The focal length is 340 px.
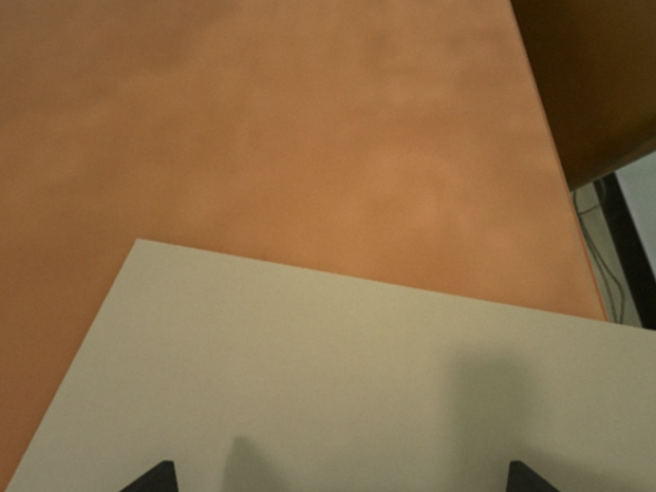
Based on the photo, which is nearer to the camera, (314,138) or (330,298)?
(330,298)

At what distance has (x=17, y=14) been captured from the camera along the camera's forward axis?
0.908 ft

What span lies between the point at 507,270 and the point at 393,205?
6.4cm

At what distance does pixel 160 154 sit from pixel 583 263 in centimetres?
23.2

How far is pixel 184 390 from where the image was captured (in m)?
0.14

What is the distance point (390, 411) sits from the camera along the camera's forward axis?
131mm

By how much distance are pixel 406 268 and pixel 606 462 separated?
104mm

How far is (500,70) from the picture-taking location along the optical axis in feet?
0.69

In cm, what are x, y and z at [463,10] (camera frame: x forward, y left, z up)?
(23.9, -10.4, 17.4)

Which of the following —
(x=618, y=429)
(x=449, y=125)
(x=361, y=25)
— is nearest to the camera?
(x=618, y=429)

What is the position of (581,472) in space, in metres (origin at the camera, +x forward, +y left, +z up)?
(0.115, -0.095, -0.083)

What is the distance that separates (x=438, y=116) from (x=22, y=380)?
242 mm

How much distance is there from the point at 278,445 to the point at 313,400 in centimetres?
2.0

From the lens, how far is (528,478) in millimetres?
84

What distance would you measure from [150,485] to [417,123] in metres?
0.20

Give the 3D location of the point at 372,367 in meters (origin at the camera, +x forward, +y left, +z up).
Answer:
(0.139, -0.021, -0.051)

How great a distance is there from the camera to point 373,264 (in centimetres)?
16.1

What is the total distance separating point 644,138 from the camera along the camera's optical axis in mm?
217

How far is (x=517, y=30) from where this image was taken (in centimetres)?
22.5

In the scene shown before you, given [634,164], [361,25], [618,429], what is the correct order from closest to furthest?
[618,429] < [361,25] < [634,164]

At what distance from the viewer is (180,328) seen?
0.507 feet

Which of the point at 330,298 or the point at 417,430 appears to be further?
the point at 330,298
